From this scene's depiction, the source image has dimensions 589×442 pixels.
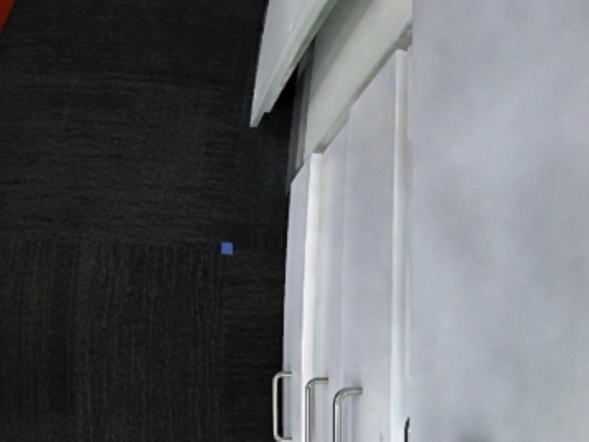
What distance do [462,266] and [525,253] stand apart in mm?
39

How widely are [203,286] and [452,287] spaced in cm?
74.0

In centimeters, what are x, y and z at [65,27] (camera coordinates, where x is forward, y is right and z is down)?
(94.5, -54.0, -45.6)

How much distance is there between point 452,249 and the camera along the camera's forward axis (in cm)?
18.7

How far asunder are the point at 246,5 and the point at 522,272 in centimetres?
107.7

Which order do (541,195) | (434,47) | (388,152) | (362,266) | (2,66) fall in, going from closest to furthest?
1. (541,195)
2. (434,47)
3. (388,152)
4. (362,266)
5. (2,66)

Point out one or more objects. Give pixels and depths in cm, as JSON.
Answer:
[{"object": "white drawer", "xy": [378, 220], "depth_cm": 42.4}]

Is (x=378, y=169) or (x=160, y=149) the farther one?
(x=160, y=149)

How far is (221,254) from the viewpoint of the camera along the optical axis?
2.953ft

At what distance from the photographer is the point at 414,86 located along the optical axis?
24.8 centimetres

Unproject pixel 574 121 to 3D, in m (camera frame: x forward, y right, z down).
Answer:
(0.124, 0.083, -0.034)

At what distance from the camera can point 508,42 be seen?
0.537 ft

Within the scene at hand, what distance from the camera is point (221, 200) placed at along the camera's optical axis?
3.040ft

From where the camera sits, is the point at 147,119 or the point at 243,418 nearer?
the point at 243,418

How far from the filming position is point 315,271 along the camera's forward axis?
0.66 metres

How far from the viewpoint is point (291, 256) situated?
762 mm

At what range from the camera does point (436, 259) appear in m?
0.20

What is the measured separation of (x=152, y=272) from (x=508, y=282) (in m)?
0.80
